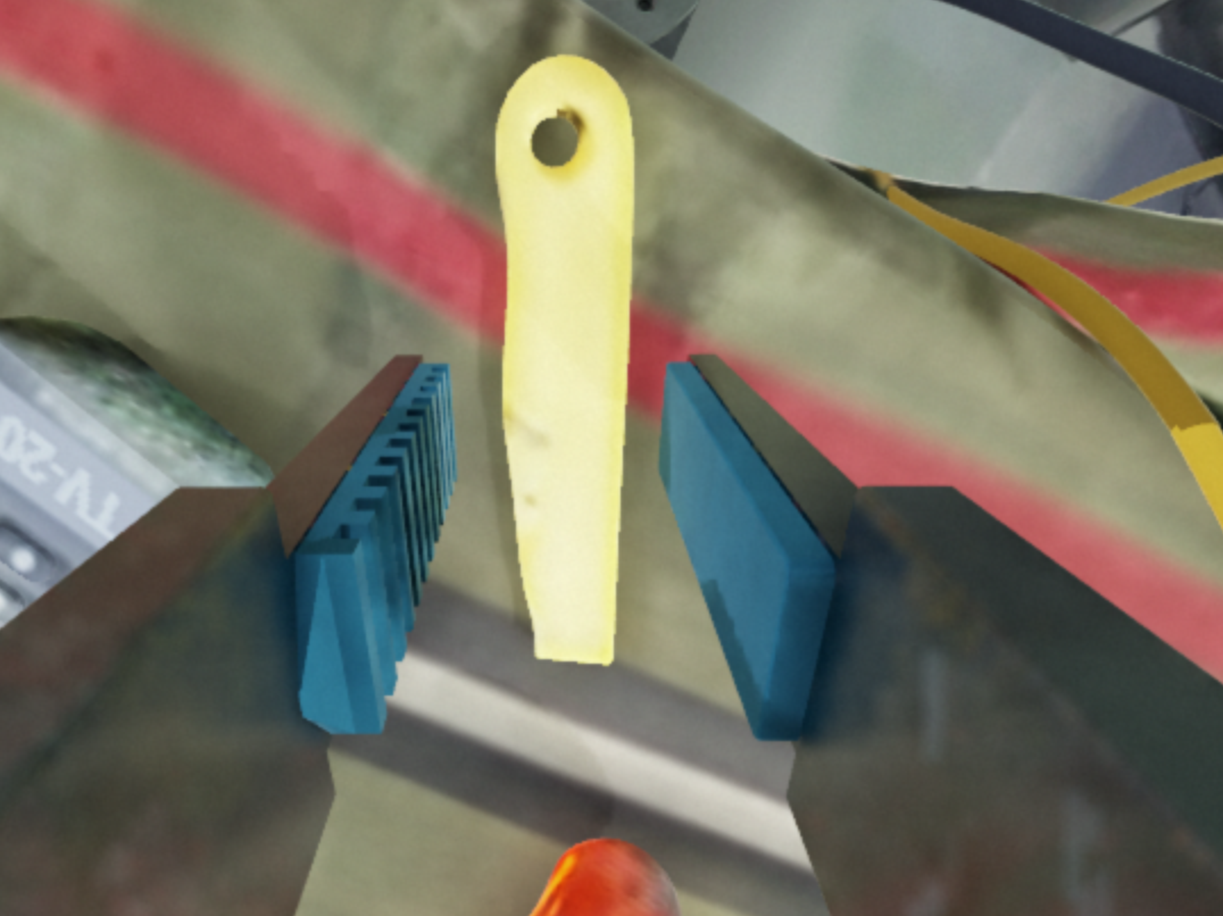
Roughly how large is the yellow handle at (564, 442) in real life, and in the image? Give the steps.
Physical span: about 8.7 cm
Edge pixels: (564, 54), (564, 661)
Span in the image = 661 - 54 = 607 px
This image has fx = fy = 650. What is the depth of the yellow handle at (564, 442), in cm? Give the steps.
Depth = focal length * physical span / span in the image = 650 * 8.7 / 607 = 9.3 cm
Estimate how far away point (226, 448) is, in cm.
9.9
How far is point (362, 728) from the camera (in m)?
0.049
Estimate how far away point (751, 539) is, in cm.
4.9
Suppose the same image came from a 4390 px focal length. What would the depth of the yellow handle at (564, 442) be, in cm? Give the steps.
Depth = focal length * physical span / span in the image = 4390 * 8.7 / 607 = 62.9 cm
